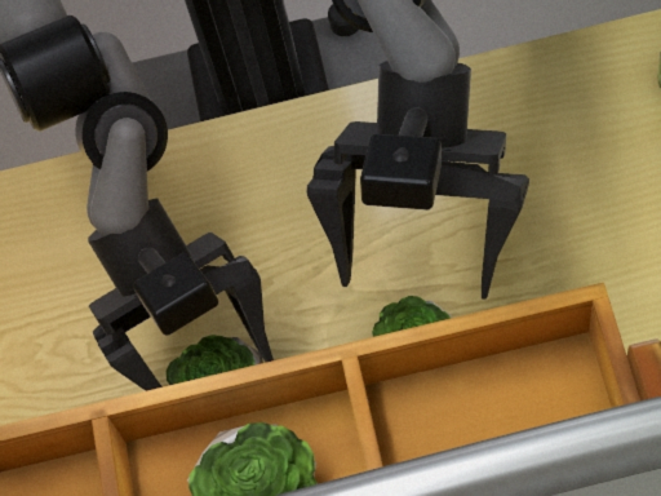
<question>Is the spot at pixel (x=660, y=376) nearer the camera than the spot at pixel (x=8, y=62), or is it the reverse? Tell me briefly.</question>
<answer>It looks like the spot at pixel (x=660, y=376) is nearer.</answer>
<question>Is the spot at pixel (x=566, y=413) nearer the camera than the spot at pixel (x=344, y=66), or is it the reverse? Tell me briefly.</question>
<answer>It looks like the spot at pixel (x=566, y=413) is nearer.</answer>
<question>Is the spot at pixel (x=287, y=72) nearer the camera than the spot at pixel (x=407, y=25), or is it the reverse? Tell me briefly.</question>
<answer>It looks like the spot at pixel (x=407, y=25) is nearer.</answer>
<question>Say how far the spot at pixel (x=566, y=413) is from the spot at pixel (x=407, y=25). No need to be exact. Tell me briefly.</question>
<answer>It comes to 0.26 meters.</answer>
